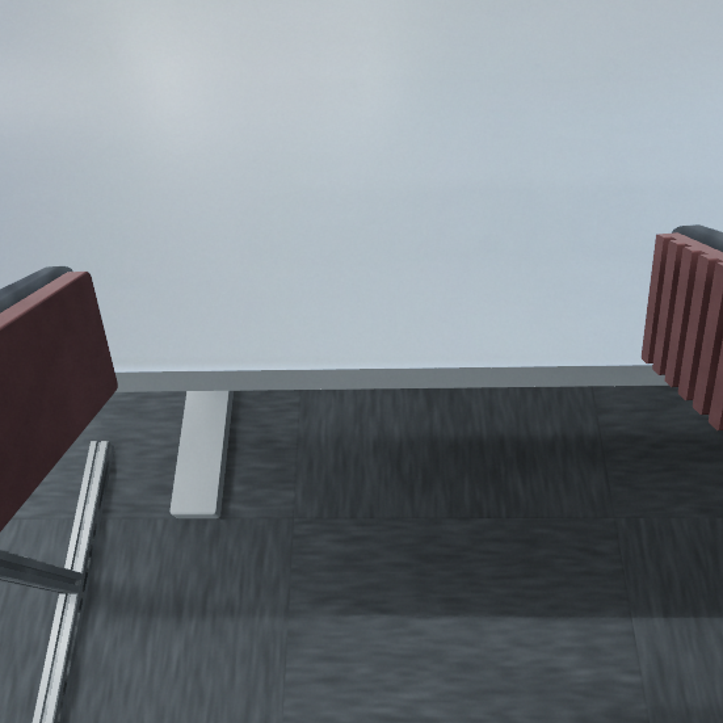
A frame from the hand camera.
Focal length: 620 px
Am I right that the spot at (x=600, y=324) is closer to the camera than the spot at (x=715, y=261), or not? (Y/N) N.
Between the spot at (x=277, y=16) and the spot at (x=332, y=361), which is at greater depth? The spot at (x=277, y=16).
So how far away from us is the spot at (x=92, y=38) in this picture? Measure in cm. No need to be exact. 42 centimetres.
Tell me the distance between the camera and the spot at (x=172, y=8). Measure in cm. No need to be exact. 43 centimetres.
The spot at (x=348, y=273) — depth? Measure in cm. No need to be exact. 33 centimetres.
